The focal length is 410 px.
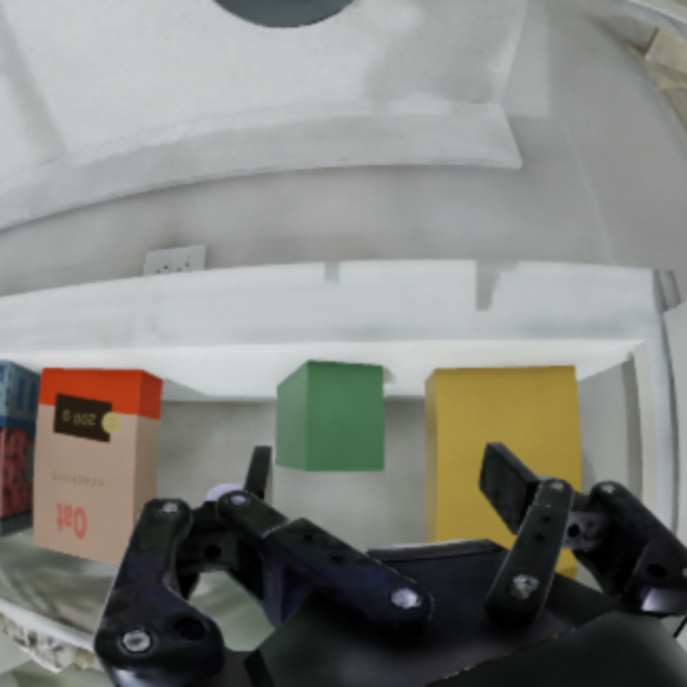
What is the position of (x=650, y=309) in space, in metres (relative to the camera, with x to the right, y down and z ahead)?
(0.231, -0.027, 0.246)

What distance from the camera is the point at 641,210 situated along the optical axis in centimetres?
60.3

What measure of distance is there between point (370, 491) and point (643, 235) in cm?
64.9

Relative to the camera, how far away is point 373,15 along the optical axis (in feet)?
1.593

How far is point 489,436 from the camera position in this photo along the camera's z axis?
308mm

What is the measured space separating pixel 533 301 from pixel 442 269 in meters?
0.065

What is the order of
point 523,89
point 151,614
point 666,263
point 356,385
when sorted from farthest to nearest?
point 523,89, point 666,263, point 356,385, point 151,614

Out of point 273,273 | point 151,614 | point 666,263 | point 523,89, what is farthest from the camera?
point 523,89

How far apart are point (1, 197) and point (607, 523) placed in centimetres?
116.0

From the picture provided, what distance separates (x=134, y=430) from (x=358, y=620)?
0.991 ft

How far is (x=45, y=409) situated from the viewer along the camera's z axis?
30.8 centimetres

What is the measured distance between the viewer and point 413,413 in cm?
52.3

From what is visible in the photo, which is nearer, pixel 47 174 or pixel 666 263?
pixel 666 263

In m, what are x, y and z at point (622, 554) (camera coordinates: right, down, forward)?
(0.085, 0.060, 0.090)

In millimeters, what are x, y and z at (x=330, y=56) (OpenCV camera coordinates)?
(-6, -479, 564)

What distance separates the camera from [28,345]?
10.45 inches

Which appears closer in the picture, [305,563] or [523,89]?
[305,563]

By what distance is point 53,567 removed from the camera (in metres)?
0.350

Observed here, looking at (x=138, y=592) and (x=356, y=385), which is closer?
(x=138, y=592)

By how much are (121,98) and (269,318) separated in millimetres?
660

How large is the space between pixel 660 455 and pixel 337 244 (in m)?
0.505

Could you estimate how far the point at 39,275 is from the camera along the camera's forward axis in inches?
25.05

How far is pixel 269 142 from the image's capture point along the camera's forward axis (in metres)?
0.652
